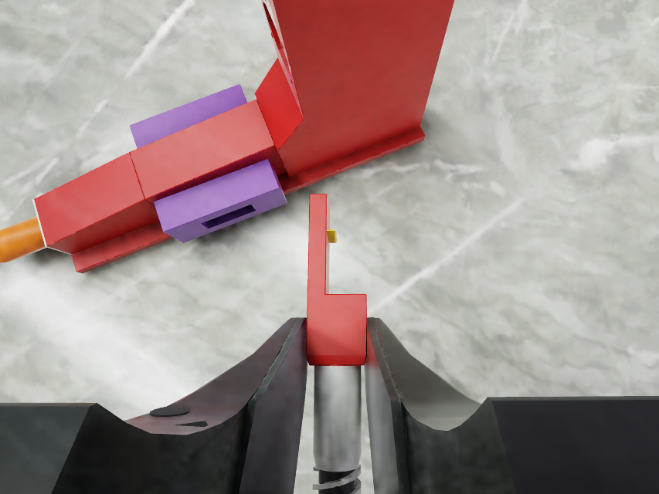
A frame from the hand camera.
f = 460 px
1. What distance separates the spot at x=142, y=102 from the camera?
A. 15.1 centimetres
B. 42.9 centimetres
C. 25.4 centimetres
C.
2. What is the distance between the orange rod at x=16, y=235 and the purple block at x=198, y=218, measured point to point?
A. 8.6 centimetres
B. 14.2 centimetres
A.
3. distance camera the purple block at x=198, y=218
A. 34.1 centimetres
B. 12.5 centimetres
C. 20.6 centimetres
C.
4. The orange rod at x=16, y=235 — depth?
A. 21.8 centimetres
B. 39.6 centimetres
A.
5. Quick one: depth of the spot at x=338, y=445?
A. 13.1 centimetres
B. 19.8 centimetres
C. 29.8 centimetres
A.
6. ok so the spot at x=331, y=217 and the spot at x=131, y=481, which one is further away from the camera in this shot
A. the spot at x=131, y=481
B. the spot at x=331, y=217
B.
